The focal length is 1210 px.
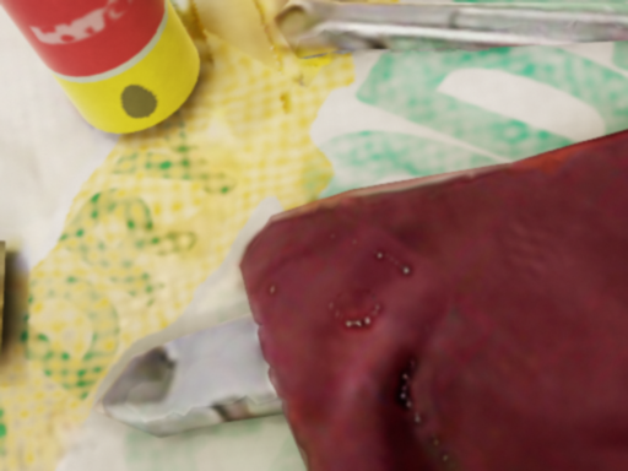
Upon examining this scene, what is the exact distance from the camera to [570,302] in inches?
9.56

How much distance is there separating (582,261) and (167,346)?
104 millimetres

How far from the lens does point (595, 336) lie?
0.234 meters

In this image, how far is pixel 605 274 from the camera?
0.244 metres

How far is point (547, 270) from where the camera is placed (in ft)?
0.827

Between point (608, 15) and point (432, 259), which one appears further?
point (608, 15)

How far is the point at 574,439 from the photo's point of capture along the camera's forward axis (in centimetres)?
22.6

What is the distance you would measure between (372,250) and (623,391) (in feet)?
0.231

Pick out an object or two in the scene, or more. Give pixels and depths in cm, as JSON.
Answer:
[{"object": "long spanner", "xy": [546, 27], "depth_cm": 31.2}]

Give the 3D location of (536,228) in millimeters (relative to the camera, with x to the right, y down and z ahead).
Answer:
(48, -1, 263)

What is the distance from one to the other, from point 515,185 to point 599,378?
6.2 cm

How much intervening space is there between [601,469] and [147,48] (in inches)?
6.09

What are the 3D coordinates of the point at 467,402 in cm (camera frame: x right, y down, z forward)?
(3.1, 3.3, 24.2)

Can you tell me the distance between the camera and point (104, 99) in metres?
0.313

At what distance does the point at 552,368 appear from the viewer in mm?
236

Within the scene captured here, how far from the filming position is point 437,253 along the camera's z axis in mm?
267

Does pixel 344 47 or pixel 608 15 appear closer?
pixel 608 15

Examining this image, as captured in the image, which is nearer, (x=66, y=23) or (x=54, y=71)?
(x=66, y=23)
